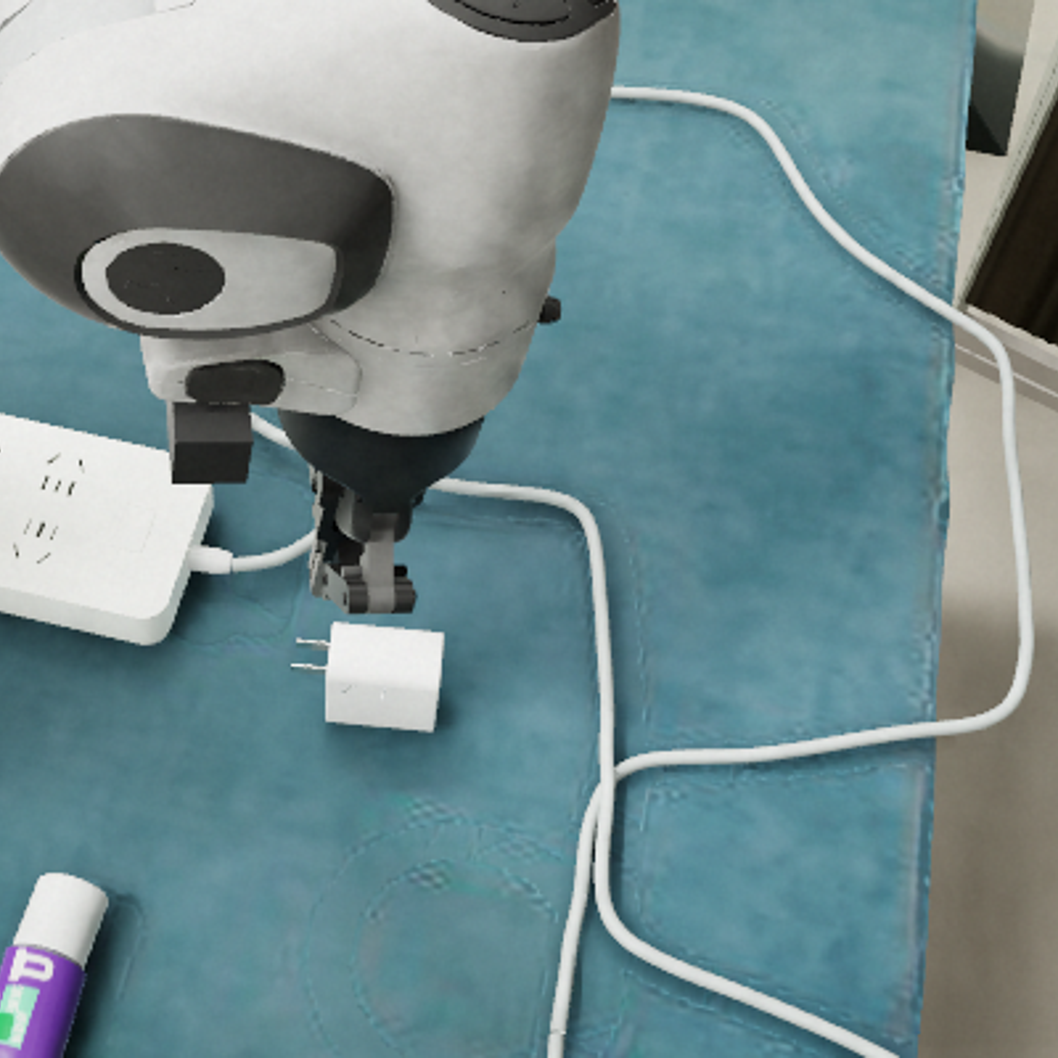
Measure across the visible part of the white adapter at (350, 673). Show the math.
Real size ~ 6.7 cm
Edges: (291, 668), (439, 682)
Size in the image = sqrt((439 - 291)**2 + (682 - 668)**2) = 149 px
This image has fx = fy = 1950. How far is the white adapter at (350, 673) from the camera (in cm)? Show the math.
Distance = focal length * real size / size in the image = 1950 * 6.7 / 149 = 87.7 cm
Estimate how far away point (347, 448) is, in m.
0.66
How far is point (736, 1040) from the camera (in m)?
0.84
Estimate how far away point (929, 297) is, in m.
1.05
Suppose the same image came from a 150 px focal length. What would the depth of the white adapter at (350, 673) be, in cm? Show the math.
Distance = focal length * real size / size in the image = 150 * 6.7 / 149 = 6.7 cm
